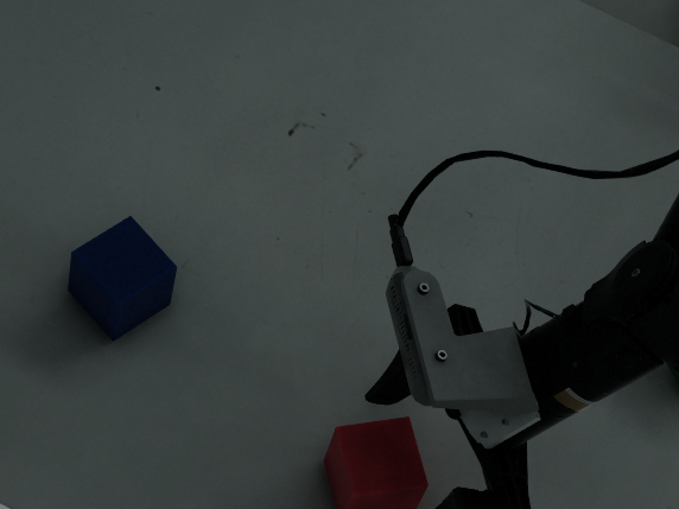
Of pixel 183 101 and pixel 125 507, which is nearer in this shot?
pixel 125 507

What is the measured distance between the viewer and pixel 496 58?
1.474 meters

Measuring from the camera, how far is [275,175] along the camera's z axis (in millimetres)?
1380

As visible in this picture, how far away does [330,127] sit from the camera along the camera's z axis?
141.1 centimetres

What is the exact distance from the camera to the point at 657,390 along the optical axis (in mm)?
1338

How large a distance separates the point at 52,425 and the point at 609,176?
407mm

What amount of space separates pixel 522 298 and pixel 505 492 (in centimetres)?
24.8

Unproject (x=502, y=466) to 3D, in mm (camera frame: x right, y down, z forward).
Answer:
(100, 130, 1159)

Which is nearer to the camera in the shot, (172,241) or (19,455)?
(19,455)

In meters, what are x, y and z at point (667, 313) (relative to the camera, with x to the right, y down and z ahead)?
(0.185, 0.033, 1.067)

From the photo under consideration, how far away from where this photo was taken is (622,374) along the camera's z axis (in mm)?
1105

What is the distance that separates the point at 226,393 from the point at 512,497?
0.229 meters

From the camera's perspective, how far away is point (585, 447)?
4.277 feet

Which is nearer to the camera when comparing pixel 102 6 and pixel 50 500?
pixel 50 500

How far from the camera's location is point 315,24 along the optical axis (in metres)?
1.461

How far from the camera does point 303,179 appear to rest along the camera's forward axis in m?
1.382

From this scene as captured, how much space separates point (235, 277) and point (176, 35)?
0.214m
